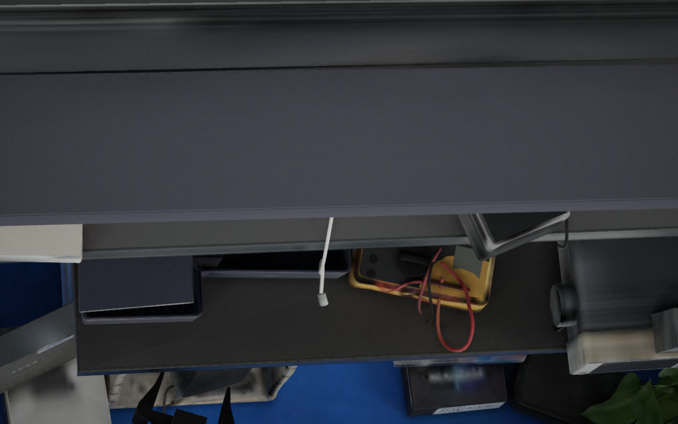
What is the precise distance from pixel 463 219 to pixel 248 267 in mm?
326

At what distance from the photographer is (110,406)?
3747 mm

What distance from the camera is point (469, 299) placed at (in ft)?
11.032

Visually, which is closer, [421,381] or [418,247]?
[418,247]

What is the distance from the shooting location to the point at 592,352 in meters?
3.343

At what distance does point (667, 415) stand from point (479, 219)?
2.474 feet

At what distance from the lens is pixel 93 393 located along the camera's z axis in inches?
145.15

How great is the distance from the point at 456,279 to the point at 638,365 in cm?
25.6

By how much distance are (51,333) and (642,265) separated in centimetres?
77.5

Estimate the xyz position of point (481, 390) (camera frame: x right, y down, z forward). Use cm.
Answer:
(20.4, 25.4, 382.3)

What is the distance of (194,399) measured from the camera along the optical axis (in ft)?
12.423

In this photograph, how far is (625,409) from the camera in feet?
12.343

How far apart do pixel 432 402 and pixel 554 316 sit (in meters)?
0.455

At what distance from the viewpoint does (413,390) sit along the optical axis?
380.5cm

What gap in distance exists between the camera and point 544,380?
3.823m

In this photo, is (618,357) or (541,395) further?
(541,395)

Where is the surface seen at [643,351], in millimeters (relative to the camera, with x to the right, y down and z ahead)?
(381, 175, 3355)

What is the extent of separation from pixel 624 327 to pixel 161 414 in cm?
64.6

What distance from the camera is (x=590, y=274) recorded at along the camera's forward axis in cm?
336.8

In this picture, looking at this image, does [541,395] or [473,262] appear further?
[541,395]

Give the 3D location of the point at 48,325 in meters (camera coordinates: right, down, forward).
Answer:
(-0.380, 0.148, 3.512)
